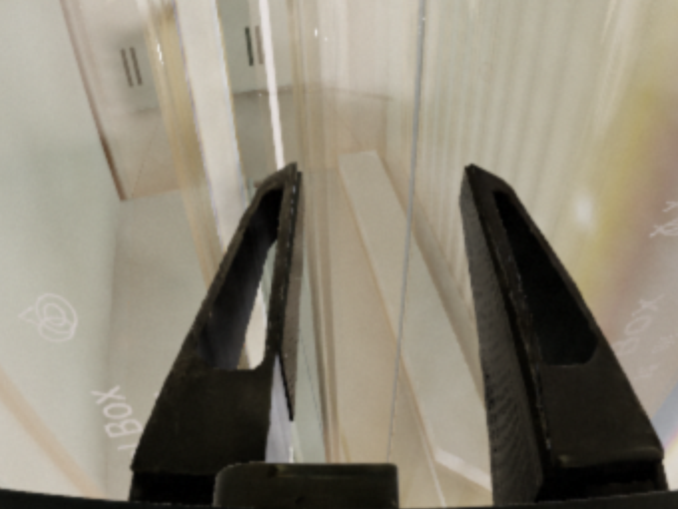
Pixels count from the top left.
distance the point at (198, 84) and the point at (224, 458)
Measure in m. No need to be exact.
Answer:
0.06
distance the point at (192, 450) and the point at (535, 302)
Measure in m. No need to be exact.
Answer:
0.06
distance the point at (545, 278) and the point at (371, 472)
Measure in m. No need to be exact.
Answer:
0.05
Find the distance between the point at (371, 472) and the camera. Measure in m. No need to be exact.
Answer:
0.06
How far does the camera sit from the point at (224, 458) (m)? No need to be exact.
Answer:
0.07
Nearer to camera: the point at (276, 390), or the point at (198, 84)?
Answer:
point at (276, 390)
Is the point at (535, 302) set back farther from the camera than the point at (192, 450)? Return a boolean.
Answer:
True
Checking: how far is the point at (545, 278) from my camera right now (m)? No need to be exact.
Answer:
0.10
